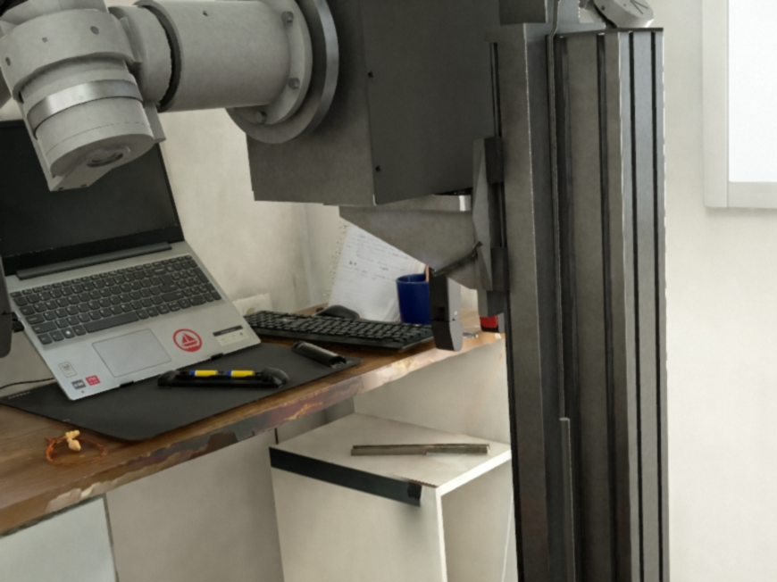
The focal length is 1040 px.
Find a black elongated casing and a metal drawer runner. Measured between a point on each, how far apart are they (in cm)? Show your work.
Black elongated casing: pixel (309, 352), depth ≈ 168.3 cm
Metal drawer runner: pixel (388, 450), depth ≈ 193.2 cm
Difference across the image ≈ 21.7 cm
Depth difference = 193.2 − 168.3 = 24.9 cm
Total distance = √(difference across the image² + depth difference²) = √(21.7² + 24.9²) = 33.0 cm
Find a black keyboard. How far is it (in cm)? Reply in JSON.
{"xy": [290, 329], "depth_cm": 182.0}
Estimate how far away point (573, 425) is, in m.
1.047
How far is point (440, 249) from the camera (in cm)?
107.0
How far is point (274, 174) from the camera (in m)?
1.064
